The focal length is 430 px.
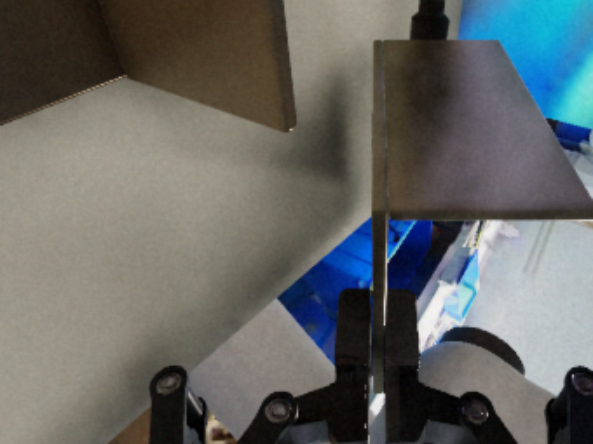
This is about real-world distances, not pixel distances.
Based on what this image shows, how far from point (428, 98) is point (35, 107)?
0.08 metres

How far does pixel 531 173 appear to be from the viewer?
75mm

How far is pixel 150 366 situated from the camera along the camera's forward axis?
0.12 meters

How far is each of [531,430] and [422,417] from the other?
0.37 meters

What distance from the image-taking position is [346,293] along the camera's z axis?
0.348 ft

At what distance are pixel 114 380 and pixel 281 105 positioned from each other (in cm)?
8.2

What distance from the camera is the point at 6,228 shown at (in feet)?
0.26

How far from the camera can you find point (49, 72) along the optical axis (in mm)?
73

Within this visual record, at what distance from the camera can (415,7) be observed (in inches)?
6.22

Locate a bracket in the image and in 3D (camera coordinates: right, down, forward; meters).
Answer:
[473, 136], at (0.039, -0.018, 0.086)

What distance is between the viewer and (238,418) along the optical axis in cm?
63.2

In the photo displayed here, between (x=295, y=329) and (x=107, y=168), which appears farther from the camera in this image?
(x=295, y=329)

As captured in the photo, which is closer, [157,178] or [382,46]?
[157,178]

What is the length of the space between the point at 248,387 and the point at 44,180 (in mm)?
585

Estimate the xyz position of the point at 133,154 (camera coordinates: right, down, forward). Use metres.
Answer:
(-0.030, -0.014, 0.091)

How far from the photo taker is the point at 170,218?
10.5 centimetres

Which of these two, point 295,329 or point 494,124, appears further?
point 295,329

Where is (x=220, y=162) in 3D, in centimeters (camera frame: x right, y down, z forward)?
(-1.7, -1.5, 11.0)
